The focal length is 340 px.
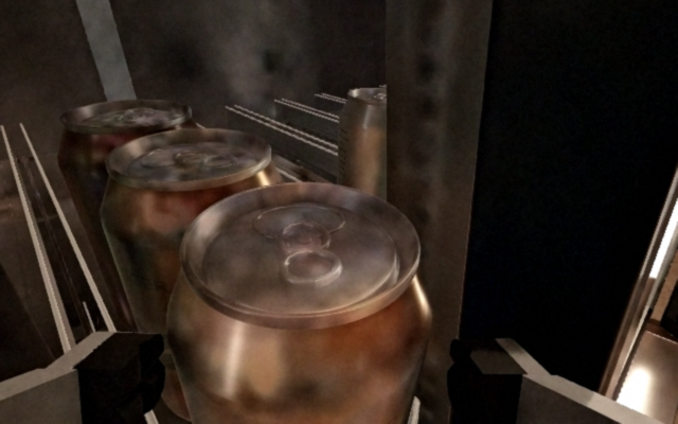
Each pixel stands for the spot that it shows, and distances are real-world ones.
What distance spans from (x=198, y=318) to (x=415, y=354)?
0.145 feet

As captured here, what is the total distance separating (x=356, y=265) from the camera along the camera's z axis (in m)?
0.077

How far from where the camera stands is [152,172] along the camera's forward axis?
114 millimetres

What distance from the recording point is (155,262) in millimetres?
106

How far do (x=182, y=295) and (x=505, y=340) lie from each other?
0.249 feet

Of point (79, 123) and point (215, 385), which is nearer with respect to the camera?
point (215, 385)

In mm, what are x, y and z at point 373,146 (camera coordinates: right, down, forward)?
(26, -50, 264)

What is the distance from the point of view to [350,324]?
6.2 centimetres

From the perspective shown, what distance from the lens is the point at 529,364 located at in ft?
0.246

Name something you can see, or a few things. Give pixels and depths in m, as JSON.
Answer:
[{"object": "orange can", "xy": [242, 333], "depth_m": 0.061}]

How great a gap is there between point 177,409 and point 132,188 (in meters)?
0.105

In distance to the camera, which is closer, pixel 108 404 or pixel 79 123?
pixel 108 404

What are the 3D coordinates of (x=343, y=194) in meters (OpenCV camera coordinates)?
(0.001, -0.005, 0.102)

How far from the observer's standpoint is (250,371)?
6.1 cm

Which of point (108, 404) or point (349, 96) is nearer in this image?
point (108, 404)

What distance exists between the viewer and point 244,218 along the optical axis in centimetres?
9.2

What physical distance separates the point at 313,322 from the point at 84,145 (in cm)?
13.9

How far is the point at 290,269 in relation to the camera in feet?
0.244
